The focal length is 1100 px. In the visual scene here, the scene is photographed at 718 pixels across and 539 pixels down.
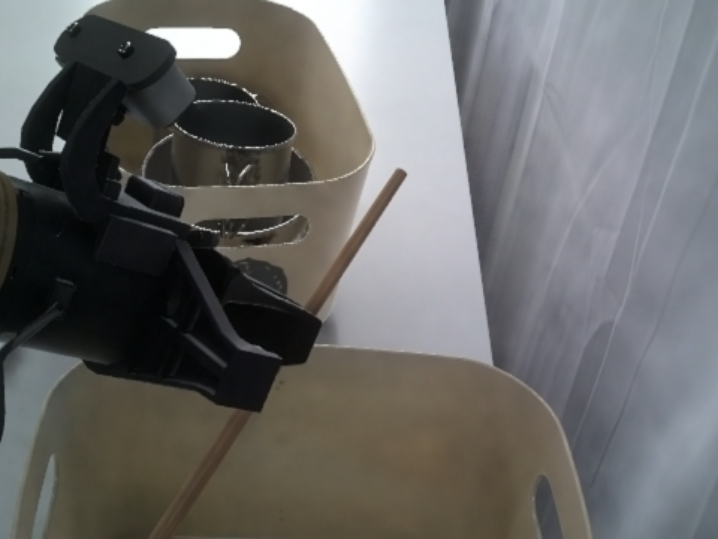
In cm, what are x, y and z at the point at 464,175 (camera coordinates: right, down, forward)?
(9.2, -8.2, 96.6)

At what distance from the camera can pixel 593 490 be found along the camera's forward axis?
0.76 meters

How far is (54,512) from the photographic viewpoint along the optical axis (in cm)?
52.8

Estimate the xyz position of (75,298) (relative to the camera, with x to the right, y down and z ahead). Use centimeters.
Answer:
(-9.6, 1.0, 37.8)

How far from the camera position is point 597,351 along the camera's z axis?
30.54 inches

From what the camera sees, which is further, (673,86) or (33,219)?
(673,86)

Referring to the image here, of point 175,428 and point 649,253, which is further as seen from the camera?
point 649,253

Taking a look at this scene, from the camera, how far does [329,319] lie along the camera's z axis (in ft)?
2.61

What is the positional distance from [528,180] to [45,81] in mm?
445

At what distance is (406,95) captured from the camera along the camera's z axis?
106.1 centimetres

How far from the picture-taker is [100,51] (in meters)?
0.40

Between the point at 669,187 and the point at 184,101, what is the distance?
368 millimetres

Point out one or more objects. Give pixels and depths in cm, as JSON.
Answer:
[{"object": "wooden chopstick", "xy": [166, 527], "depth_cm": 46.9}]

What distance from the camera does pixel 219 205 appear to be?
66.4cm

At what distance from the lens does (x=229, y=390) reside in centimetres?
36.1

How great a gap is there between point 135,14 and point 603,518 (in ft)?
1.63

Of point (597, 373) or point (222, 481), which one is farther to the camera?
point (597, 373)

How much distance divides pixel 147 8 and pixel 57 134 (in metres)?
0.46
